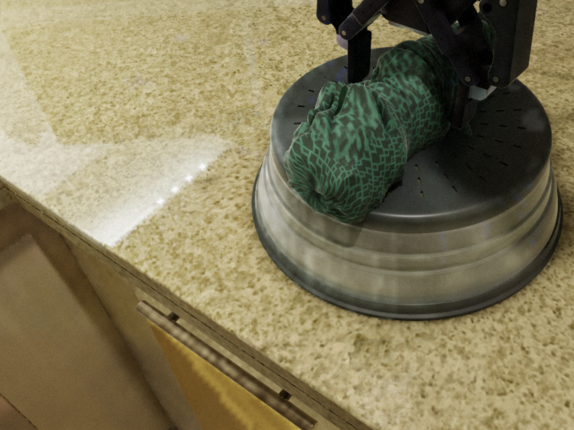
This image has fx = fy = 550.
the surface at (339, 270) depth from viewpoint (inches): 15.7
larger camera distance the surface at (290, 115) or the surface at (484, 48): surface at (290, 115)
the surface at (231, 27) observed depth (inches): 27.9
3D distance between the surface at (339, 270) and the surface at (231, 27) (inches): 17.0
the surface at (516, 335) distance from lens (inches): 15.2
viewer distance to the surface at (432, 416) (inches): 13.9
depth reading for the surface at (188, 147) (inches): 21.8
